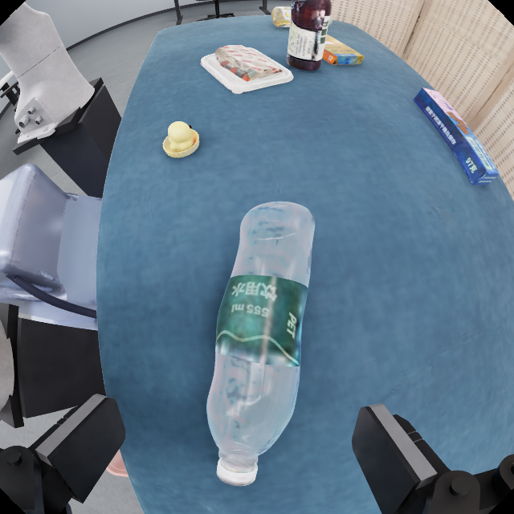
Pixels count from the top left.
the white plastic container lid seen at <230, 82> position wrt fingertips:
left by 36 mm; up by 333 mm; forward by 258 mm
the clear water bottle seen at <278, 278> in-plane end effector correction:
right by 22 mm; up by 41 mm
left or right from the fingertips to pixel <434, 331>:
right
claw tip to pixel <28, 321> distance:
337 mm
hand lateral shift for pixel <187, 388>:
left by 54 mm
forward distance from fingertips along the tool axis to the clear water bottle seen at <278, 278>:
86 mm
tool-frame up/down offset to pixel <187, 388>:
down by 63 mm
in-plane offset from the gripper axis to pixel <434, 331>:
right by 197 mm; down by 26 mm
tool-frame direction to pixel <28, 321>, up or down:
down
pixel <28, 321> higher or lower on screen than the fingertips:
higher
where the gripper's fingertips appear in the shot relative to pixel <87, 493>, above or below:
above
